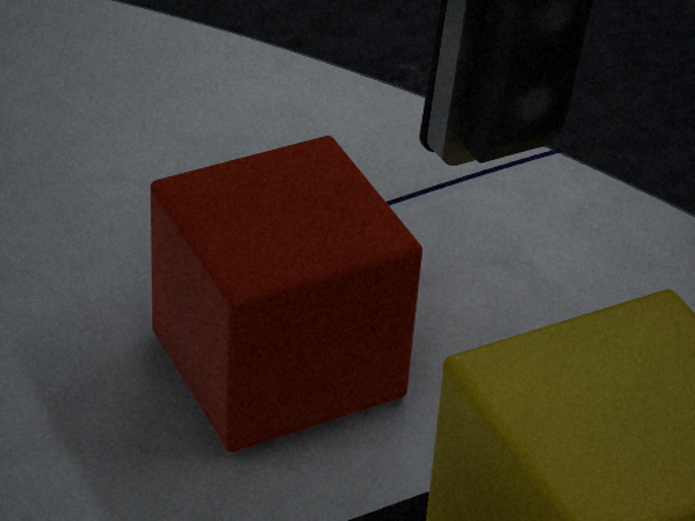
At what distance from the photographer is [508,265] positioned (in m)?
0.51

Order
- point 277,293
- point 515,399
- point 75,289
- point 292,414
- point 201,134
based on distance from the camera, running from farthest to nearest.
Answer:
point 201,134 > point 75,289 > point 292,414 > point 277,293 > point 515,399

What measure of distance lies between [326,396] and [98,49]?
0.18m

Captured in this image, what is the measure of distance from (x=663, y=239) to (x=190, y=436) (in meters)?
0.15

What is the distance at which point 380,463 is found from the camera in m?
0.45

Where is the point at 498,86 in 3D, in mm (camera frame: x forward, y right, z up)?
(282, 23, 26)

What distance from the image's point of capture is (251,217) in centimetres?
44.2

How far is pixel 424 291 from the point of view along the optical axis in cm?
50.2

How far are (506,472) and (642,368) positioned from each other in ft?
0.11

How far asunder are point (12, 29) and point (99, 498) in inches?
7.98

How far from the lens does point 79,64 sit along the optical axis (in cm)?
57.6

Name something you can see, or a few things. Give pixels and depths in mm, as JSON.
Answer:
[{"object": "red cube", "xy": [315, 305], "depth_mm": 432}]

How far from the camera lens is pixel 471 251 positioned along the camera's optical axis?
1.693ft

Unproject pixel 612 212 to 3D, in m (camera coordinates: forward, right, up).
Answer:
(0.533, 0.076, 0.014)

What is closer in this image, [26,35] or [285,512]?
[285,512]

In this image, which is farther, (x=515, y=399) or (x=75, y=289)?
(x=75, y=289)

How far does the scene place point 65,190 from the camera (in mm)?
528

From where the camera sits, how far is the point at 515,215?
529 mm
